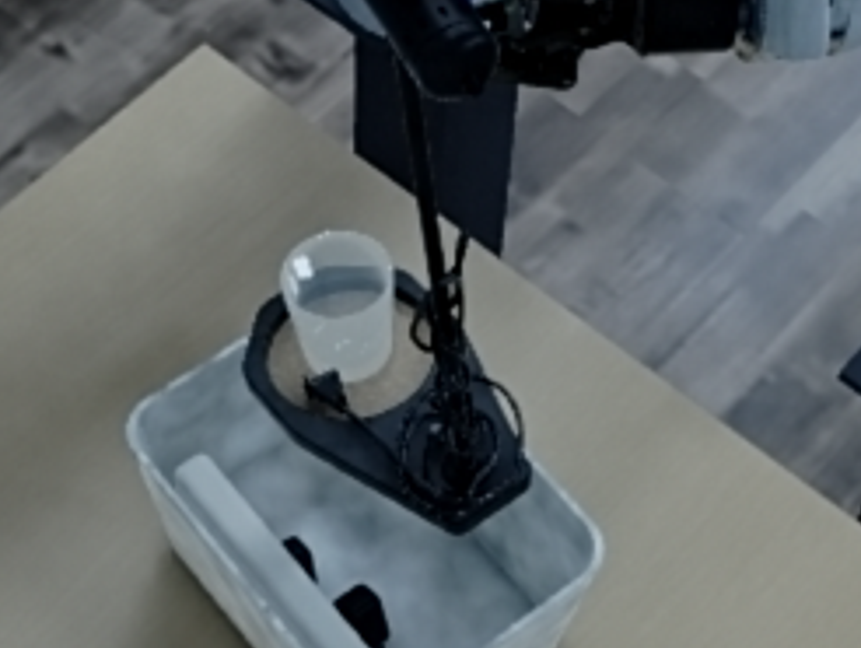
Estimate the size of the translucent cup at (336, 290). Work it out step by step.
Real span: about 9.3 cm
Edge pixels: (336, 231), (336, 370)
Span in the image = 370 - 231 = 139 px
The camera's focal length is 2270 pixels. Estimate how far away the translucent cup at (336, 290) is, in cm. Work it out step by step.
Distance from the camera = focal length * real span / span in the image = 2270 * 9.3 / 139 = 151.9 cm
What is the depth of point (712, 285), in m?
2.807
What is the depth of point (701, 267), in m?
2.820
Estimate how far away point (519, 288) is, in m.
1.871
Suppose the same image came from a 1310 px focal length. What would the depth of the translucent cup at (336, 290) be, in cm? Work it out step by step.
Distance from the camera = focal length * real span / span in the image = 1310 * 9.3 / 139 = 87.6 cm
